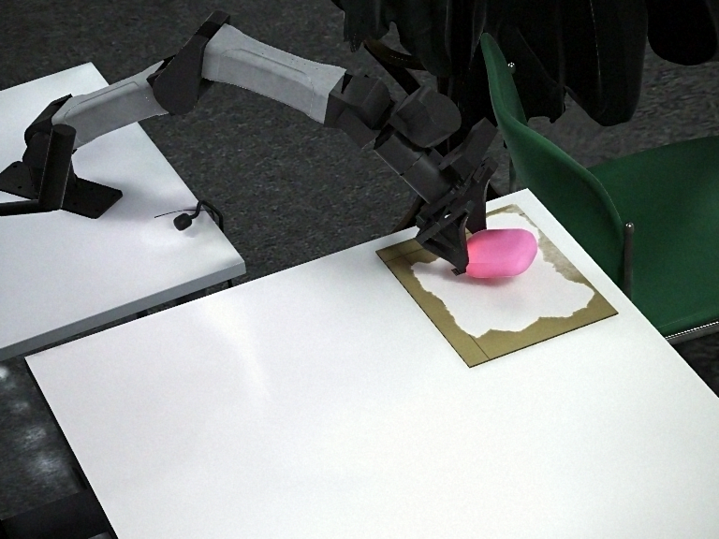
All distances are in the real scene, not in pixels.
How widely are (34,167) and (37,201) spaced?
3.175 feet

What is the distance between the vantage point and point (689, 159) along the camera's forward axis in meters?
3.737

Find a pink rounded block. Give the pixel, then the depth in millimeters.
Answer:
[491,256], 2990 millimeters

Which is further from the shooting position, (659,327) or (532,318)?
(659,327)

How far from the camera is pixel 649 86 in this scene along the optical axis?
4.727 m

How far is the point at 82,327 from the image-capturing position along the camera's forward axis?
304.5cm

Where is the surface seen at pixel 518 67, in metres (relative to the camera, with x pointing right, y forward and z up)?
(0.252, 3.607, 0.320)

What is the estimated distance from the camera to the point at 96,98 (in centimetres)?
312.2

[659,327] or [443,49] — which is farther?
[443,49]

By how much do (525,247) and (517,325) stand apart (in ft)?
0.341

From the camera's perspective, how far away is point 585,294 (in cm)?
301.0

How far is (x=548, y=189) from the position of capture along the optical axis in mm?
3329

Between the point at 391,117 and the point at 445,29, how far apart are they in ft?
2.451

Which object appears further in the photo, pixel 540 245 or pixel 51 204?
pixel 540 245

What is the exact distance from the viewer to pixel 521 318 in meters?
2.982

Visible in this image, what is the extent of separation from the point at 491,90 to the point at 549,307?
52.0cm

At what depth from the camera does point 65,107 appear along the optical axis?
317.2 centimetres

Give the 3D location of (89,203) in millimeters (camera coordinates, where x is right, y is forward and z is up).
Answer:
(-386, 3245, 94)
